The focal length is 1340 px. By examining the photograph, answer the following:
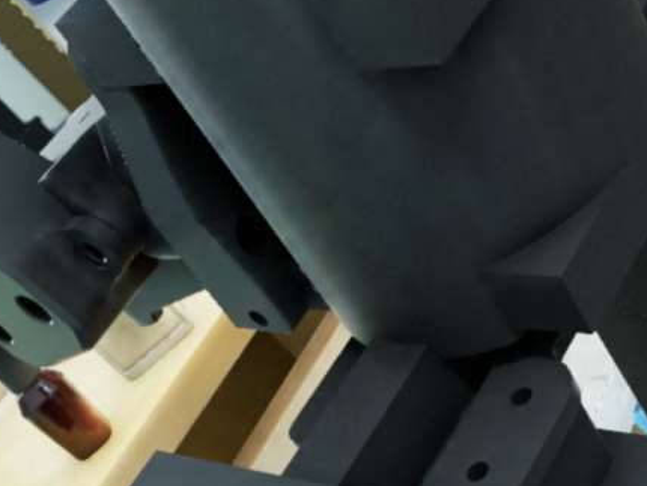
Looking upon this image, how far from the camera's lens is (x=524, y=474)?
0.513ft

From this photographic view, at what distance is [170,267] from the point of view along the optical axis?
0.676 feet

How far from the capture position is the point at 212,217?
0.591 feet

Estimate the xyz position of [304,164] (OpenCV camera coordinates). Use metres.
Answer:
(-0.002, -0.009, 0.156)

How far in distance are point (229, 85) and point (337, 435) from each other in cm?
4.6

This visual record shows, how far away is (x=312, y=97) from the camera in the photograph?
0.15 metres

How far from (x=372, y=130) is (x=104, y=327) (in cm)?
6.6

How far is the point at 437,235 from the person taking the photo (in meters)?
0.16

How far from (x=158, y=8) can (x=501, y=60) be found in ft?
0.12

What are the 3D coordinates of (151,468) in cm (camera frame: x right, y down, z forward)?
(-2.2, 2.9, 17.3)

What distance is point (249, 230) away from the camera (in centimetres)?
18.9

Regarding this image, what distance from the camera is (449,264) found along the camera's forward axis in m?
0.16

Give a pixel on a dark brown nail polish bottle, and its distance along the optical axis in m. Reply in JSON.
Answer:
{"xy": [82, 425], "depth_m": 0.460}

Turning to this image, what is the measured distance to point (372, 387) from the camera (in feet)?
0.56

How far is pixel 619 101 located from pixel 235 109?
0.150 ft
